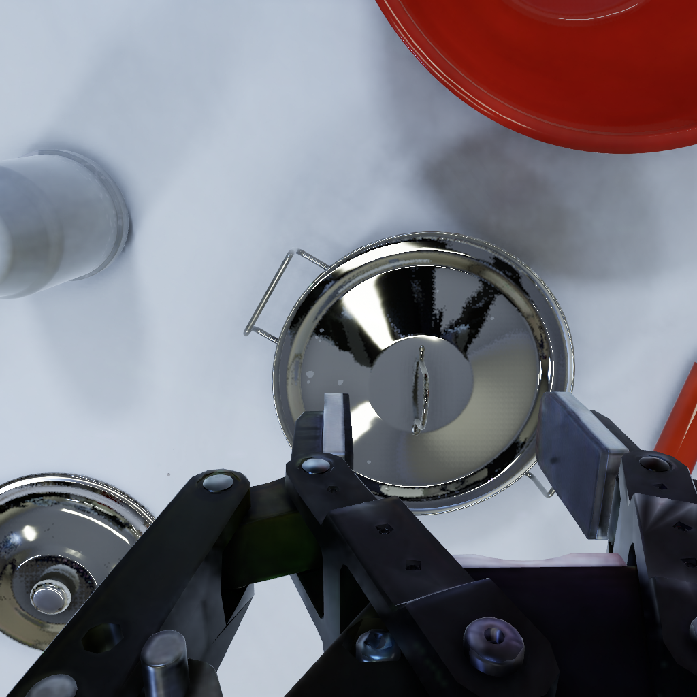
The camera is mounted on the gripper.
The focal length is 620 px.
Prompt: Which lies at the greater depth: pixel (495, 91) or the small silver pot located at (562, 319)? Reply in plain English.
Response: From the camera's viewpoint, the farther of pixel (495, 91) and the small silver pot located at (562, 319) is the small silver pot located at (562, 319).

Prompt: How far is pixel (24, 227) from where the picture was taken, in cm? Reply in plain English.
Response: The distance from the camera to pixel (24, 227) is 16.4 centimetres.

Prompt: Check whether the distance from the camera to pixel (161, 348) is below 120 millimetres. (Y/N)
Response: N.

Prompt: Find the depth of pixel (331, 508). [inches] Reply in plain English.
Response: The range from the camera to pixel (331, 508) is 4.2 inches.

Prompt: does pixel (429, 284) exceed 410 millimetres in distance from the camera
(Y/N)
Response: N.

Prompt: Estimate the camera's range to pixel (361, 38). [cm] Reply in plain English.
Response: Seen from the camera, pixel (361, 38) lies at a depth of 21.0 centimetres.

